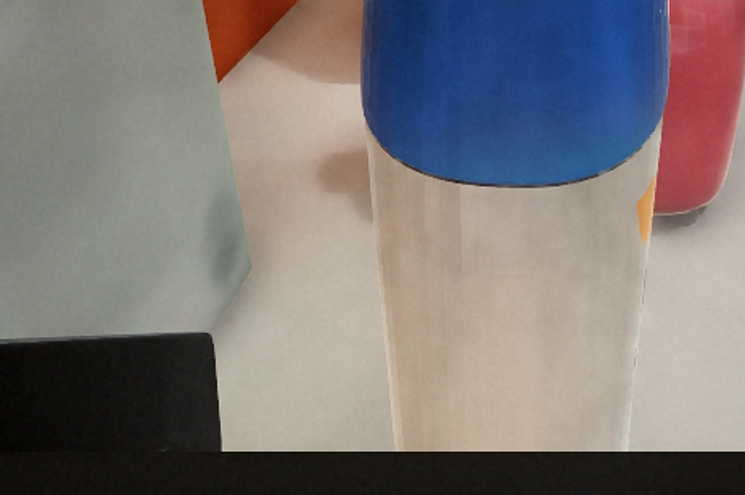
the surface at column 90, row 2 along-axis offset from the gripper tips: 9 cm
distance from camera to the surface at column 620, row 92: 12 cm
finger-to-surface at column 552, row 262 gap: 2 cm
